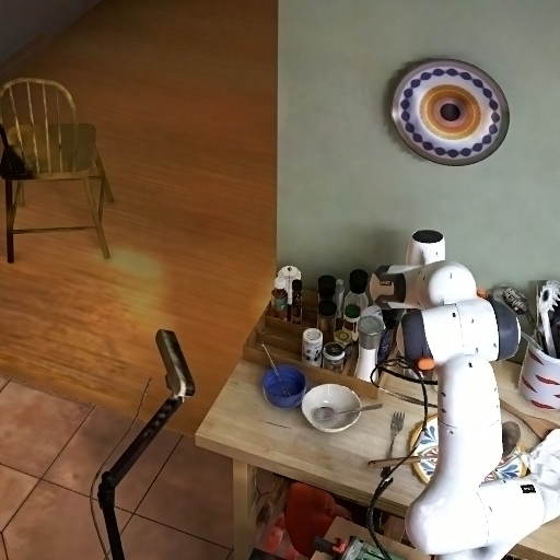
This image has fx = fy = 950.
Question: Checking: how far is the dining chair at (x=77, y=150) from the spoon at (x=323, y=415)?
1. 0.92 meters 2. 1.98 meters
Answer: 2

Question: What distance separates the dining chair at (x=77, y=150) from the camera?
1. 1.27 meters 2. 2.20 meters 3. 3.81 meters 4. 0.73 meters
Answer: 3

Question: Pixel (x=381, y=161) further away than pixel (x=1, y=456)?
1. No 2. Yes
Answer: 1

